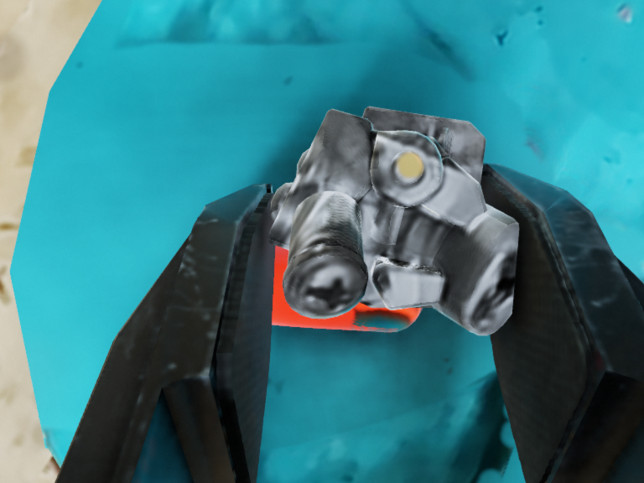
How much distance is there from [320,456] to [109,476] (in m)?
0.100

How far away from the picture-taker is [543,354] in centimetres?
6.6

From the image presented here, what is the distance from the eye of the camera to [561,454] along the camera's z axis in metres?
0.063

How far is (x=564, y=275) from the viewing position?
6.3 cm

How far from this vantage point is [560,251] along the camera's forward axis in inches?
2.54

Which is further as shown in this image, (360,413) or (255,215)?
(360,413)

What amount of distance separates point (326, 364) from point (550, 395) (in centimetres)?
8.5

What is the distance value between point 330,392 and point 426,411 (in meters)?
0.025

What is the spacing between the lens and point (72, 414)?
0.477 feet

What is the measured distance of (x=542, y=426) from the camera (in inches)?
2.63

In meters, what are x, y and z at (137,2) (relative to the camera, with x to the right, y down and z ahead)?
(-0.046, -0.060, 0.142)

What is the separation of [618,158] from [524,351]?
9.2 cm

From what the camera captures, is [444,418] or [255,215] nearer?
[255,215]

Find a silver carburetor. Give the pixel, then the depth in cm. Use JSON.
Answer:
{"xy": [387, 228], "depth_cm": 8.1}

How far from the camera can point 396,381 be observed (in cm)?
14.4

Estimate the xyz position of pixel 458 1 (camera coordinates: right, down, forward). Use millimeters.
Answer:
(34, -60, 142)

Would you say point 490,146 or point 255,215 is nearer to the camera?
point 255,215

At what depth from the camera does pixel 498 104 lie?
0.142 m
